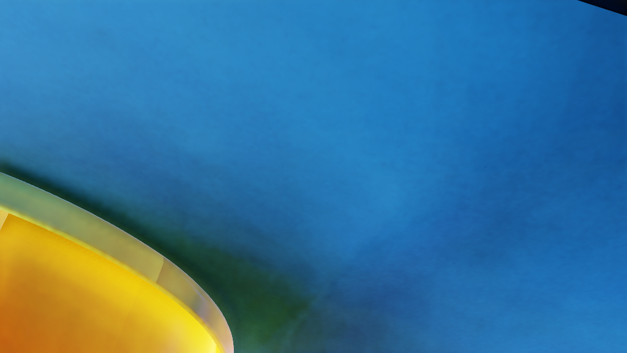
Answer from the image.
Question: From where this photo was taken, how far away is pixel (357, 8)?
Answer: 12.2 cm

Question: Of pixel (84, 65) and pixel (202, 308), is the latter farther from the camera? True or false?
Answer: true

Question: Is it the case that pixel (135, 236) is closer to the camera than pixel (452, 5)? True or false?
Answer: false

